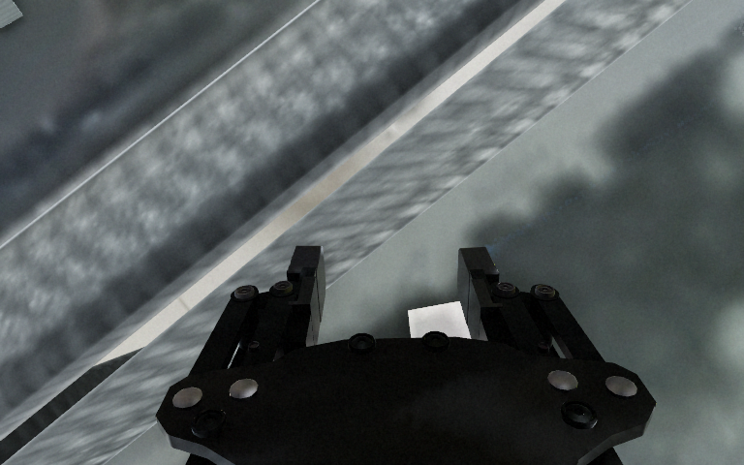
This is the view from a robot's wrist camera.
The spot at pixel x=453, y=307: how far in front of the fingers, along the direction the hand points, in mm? 18 mm
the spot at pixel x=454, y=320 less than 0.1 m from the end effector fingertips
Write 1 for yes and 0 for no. 1
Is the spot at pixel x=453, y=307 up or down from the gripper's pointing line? Down
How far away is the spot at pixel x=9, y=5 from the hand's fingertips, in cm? 19.1 cm
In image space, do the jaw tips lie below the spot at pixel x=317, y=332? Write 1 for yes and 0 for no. 0
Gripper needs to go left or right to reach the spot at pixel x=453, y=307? Right
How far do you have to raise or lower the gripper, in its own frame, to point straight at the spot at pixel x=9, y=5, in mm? Up: 75 mm
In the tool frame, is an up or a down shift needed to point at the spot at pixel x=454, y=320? Down
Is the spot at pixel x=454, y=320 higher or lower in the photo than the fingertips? Lower
